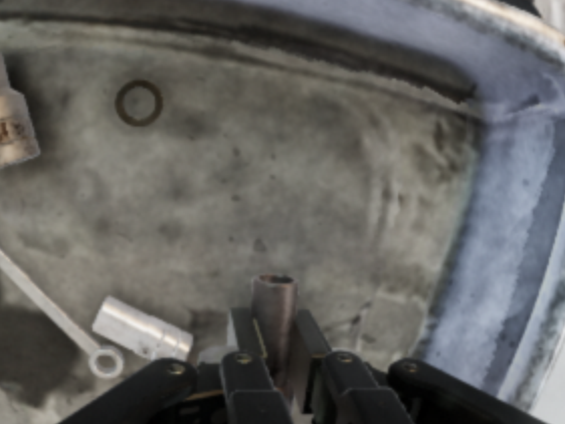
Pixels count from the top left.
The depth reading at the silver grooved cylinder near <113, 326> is 166 millimetres.
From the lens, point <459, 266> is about 196 millimetres away.
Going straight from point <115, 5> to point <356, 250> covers 136 millimetres.
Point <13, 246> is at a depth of 168 millimetres.
